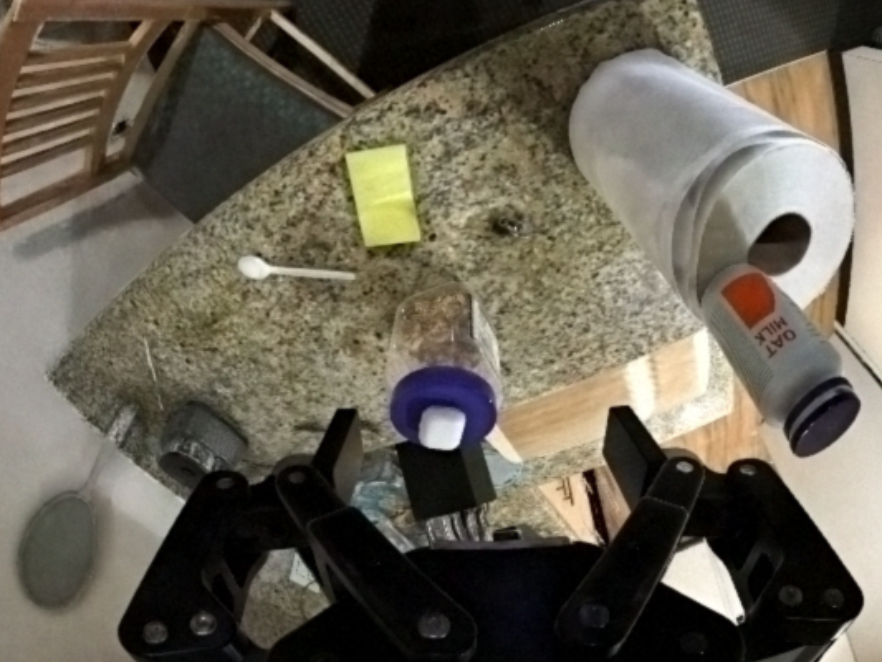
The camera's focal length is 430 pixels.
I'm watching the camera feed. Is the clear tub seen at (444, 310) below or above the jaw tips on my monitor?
The clear tub seen at (444, 310) appears above the jaw tips in the photo.
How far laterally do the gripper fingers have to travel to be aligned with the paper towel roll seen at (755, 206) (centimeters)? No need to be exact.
For the paper towel roll seen at (755, 206): 15 centimeters right.
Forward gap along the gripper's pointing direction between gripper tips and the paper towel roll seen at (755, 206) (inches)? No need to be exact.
Approx. 2 inches.
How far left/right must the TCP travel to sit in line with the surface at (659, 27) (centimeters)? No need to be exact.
Estimate: 20 centimeters right.
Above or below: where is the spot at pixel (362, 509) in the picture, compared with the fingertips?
In the picture, the spot at pixel (362, 509) is below the fingertips.
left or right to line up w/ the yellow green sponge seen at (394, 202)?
Should be left.
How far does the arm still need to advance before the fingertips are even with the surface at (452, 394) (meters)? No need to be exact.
0.24 meters.
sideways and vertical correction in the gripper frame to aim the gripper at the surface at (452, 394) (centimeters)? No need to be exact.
Aligning the claw with the surface at (452, 394) in the end effector's frame takes 2 centimeters left and 11 centimeters down.
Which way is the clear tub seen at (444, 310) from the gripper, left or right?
My answer: left.
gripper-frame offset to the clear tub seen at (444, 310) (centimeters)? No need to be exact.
The hand-frame displacement from the fingertips to the clear tub seen at (444, 310) is 3 centimeters left, 5 centimeters down and 32 centimeters forward.
